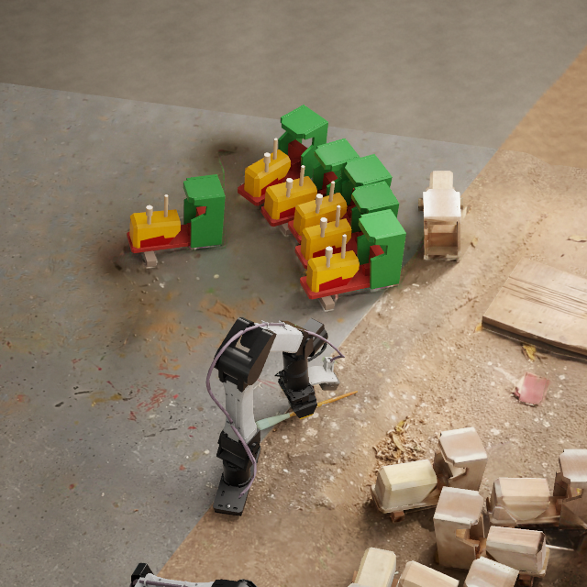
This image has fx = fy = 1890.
Query: Please report the distance between the lens and the spot at pixel <514, 301>. Round it.
Result: 4.7 m
Query: How far do you reckon the light wooden plank seen at <553, 317> is from the spot at pixel <144, 213>? Round it.
Result: 1.1 m
Query: The light wooden plank seen at <553, 317> is less than 2.1 m from camera, true?
Result: no
Query: the depth at the spot at pixel <300, 249>? Round it.
Result: 4.9 m
Query: In three-dimensional space, how far apart are the spot at pixel <562, 306> and the painted toy vehicle seen at <150, 238>? Round it.
Result: 1.1 m
Query: How far does the painted toy vehicle seen at <150, 238> lie from the point of view of this shot? Round it.
Result: 4.9 m
